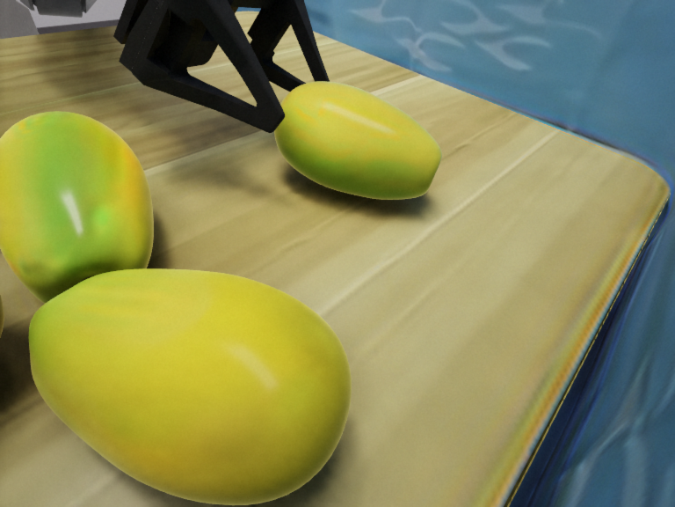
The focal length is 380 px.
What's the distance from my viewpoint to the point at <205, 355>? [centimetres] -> 9.6
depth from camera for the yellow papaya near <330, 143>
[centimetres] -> 22.5
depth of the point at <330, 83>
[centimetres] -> 23.8
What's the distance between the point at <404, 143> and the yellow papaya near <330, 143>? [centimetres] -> 4.4
